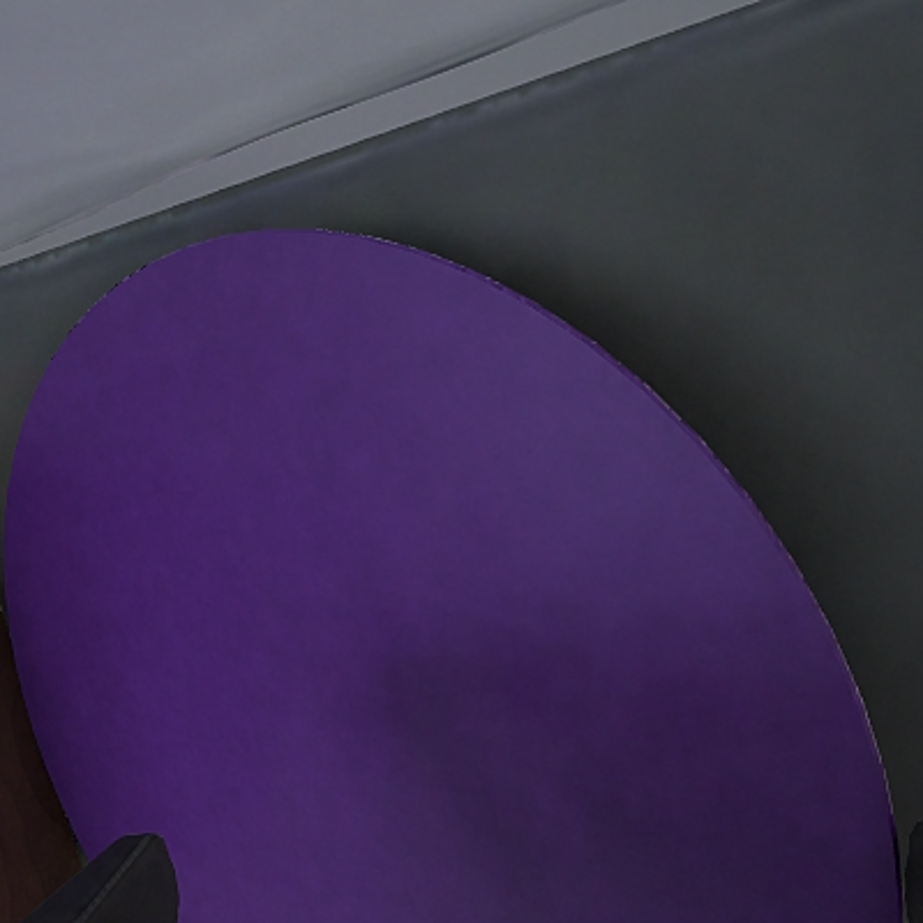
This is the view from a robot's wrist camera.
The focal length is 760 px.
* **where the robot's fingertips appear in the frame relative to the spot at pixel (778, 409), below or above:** Below.
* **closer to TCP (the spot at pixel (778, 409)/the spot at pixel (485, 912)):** The spot at pixel (485, 912).
